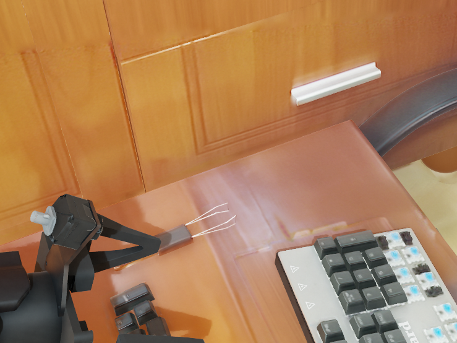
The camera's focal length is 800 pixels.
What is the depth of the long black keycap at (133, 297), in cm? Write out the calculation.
True span ≈ 3.7 cm
Opposite edges: (112, 307), (150, 290)
Span in the image = √((150 - 112)² + (307 - 290)²) = 42 px
Distance = focal length · true span / span in the image = 800 · 3.7 / 42 = 70.5 cm
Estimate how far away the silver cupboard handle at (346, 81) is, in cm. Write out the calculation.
True span ≈ 10.6 cm
Opposite edges: (295, 99), (380, 71)
Span in the image = √((380 - 295)² + (99 - 71)²) = 89 px
Distance = focal length · true span / span in the image = 800 · 10.6 / 89 = 95.3 cm
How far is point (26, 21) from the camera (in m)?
0.714
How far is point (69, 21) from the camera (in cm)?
72.8
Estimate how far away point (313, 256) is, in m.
0.712
